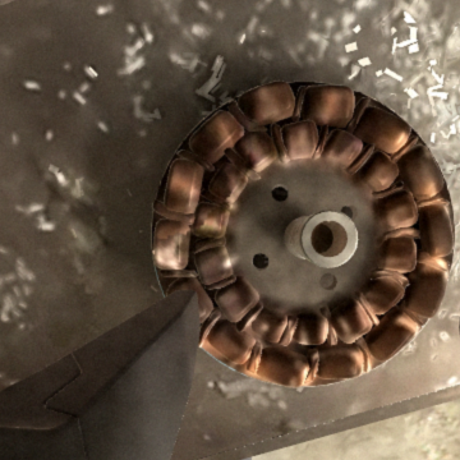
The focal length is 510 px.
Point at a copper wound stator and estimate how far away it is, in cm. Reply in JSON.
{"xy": [214, 235], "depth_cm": 22.2}
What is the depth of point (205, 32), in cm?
23.9
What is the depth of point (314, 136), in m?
0.218
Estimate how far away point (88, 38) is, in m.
0.240
